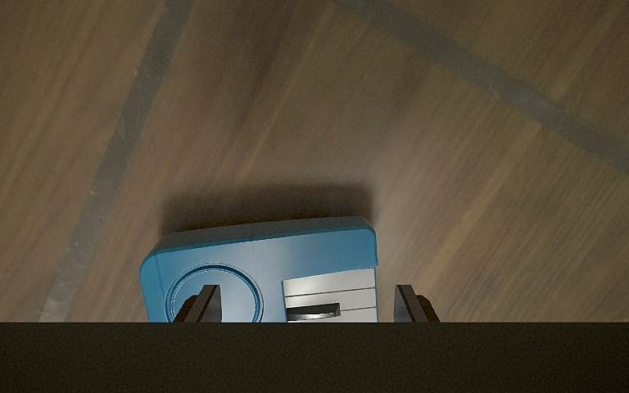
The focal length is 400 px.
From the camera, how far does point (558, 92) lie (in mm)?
292

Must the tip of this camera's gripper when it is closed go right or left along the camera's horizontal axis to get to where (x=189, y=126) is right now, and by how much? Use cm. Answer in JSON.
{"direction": "left", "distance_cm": 8.8}

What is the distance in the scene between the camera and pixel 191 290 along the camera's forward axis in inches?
10.75

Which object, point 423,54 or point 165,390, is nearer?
point 165,390

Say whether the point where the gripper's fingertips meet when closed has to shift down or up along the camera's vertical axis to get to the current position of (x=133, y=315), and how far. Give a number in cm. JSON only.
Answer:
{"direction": "down", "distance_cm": 4.9}

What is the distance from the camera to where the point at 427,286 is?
32.9cm

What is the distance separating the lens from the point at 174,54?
0.929ft

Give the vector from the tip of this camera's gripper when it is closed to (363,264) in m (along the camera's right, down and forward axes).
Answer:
(0.038, -0.002, 0.081)

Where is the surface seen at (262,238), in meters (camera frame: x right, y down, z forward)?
(-0.035, 0.028, 0.270)

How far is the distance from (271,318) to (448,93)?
205 mm

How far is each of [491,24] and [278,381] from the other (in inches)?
12.07

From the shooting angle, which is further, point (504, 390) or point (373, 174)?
point (373, 174)

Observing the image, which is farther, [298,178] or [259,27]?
[298,178]

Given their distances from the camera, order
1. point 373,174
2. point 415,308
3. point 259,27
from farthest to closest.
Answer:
point 373,174 > point 259,27 > point 415,308

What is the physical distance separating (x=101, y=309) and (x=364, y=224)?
22.8 centimetres

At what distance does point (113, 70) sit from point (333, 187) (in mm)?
179

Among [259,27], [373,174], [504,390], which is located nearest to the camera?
[504,390]

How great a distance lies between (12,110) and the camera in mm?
291

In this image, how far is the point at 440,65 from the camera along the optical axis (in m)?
0.287

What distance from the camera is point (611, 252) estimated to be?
0.323 metres

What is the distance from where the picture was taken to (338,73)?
0.287 metres

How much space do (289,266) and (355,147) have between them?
3.93 inches

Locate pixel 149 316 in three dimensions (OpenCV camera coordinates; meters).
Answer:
(-0.113, 0.082, 0.276)

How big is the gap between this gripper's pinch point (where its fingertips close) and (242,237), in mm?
84

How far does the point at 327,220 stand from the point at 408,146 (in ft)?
0.270

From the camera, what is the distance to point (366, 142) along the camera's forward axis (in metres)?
0.299

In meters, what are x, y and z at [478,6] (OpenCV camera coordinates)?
(0.113, -0.131, 0.277)
